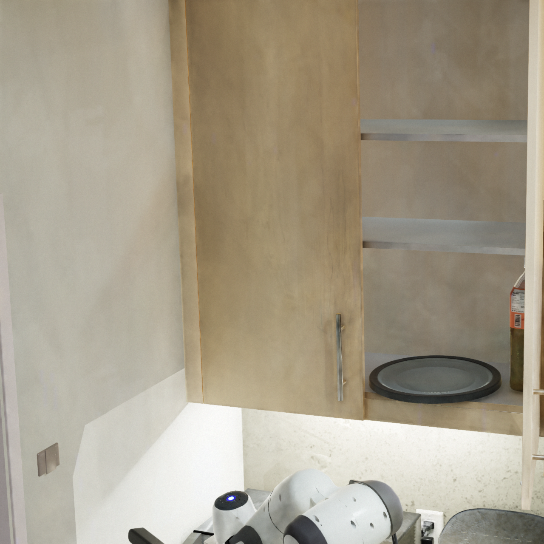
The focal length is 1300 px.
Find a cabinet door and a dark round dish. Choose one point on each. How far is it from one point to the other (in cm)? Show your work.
Cabinet door: at (533, 248), depth ≈ 229.8 cm
Dark round dish: at (415, 382), depth ≈ 295.1 cm
Offset in the image plane ≈ 32.2 cm
Depth offset = 295.1 - 229.8 = 65.3 cm
Distance = √(offset in the image plane² + depth offset²) = √(32.2² + 65.3²) = 72.8 cm
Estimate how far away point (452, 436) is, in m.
3.171
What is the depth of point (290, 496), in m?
2.239
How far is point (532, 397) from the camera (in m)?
2.369
